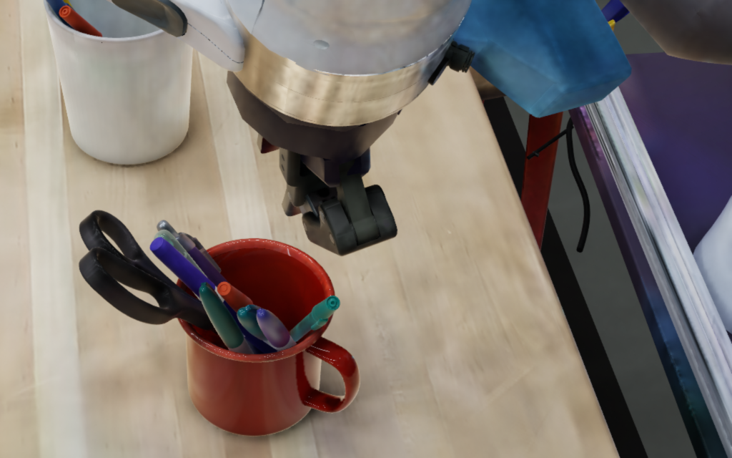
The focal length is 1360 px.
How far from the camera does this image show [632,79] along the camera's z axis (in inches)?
46.99

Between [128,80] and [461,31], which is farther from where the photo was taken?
[128,80]

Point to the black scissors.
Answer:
[93,269]

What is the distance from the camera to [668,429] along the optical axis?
2039mm

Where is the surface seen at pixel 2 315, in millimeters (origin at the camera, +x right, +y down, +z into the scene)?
(-226, 54, 847)

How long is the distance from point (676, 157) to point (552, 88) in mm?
654

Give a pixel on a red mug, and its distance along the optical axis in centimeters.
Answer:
[284,384], 76.4 centimeters

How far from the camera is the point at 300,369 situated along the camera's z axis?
765mm

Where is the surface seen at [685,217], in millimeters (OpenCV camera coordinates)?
(254, -9, 1078)

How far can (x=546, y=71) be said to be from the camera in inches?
19.65

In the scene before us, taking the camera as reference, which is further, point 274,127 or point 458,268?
point 458,268

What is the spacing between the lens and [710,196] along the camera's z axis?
1097 millimetres

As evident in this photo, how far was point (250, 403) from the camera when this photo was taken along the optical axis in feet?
2.524

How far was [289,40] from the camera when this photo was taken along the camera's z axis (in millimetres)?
432

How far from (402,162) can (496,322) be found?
157 millimetres

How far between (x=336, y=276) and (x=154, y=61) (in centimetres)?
18.3

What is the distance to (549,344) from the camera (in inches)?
33.95

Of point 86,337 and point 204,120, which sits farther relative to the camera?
point 204,120

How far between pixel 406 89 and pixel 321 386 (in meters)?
0.386
